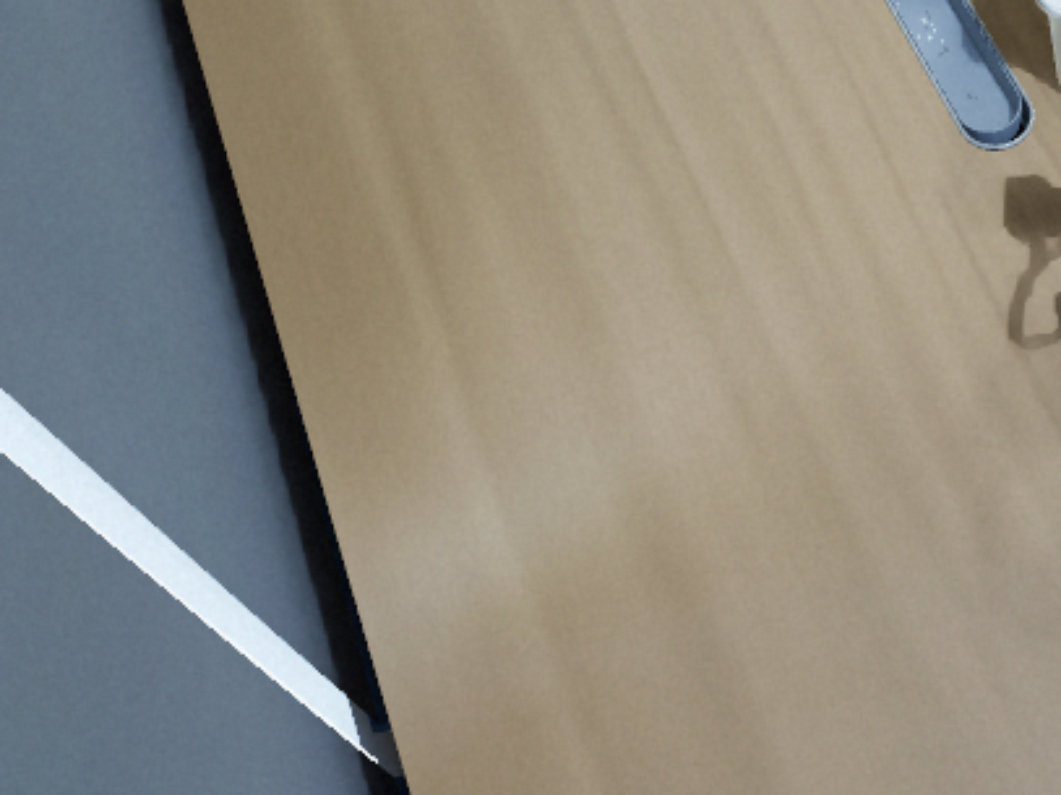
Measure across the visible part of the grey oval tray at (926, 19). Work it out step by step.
Real span ~ 6.6 cm
Edges: (922, 68), (987, 29)
Apparent span = sqrt((987 - 922)**2 + (68 - 29)**2) = 76 px
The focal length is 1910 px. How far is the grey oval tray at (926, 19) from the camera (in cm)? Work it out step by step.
Distance = focal length * real span / apparent span = 1910 * 6.6 / 76 = 165.9 cm
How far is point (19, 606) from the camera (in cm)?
97.7
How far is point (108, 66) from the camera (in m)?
1.68
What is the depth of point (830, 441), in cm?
147.4
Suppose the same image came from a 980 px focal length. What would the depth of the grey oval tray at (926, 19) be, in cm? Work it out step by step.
Distance = focal length * real span / apparent span = 980 * 6.6 / 76 = 85.1 cm
